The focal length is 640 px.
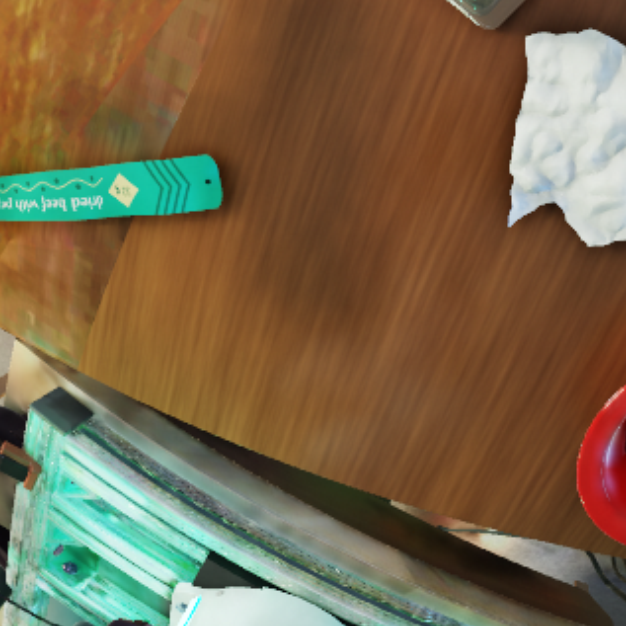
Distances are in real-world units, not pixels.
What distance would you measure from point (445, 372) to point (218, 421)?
0.16 m

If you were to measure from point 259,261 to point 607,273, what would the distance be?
0.20 meters

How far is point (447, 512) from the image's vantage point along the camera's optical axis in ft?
1.36

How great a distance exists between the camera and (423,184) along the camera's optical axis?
331 mm

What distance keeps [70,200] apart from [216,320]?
12.3 cm

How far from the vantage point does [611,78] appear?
0.26 metres

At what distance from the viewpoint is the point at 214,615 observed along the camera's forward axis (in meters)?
0.46

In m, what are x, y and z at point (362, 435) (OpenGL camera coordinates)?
(0.030, -0.079, -0.408)

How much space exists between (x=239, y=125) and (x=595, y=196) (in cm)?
19.8

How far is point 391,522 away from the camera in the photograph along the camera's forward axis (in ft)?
1.77

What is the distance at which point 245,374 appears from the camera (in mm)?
416

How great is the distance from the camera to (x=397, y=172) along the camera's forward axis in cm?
33.2

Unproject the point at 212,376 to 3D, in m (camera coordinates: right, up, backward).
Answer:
(-0.068, -0.043, -0.425)

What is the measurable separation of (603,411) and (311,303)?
0.18 meters

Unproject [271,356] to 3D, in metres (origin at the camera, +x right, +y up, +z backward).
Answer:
(-0.026, -0.027, -0.404)

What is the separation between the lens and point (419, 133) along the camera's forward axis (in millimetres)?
320

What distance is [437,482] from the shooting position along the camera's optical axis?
0.41 m
